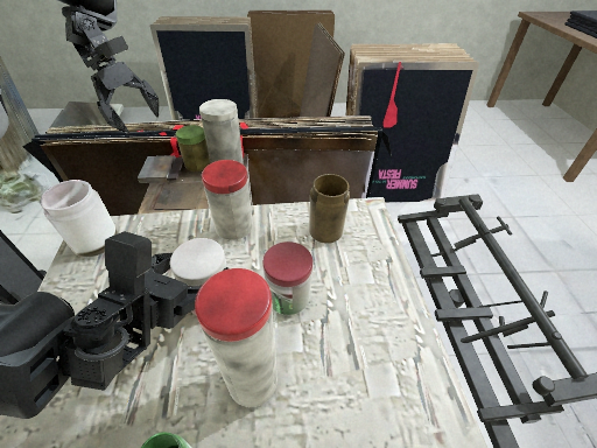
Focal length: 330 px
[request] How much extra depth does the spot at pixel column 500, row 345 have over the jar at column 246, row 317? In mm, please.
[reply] 289 millimetres
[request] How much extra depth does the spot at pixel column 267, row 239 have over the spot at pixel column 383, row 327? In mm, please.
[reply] 152 millimetres
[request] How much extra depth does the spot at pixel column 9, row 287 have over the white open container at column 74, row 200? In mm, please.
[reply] 225 millimetres
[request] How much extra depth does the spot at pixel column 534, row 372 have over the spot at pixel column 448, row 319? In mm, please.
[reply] 659 millimetres
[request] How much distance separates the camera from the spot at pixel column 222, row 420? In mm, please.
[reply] 535 millimetres
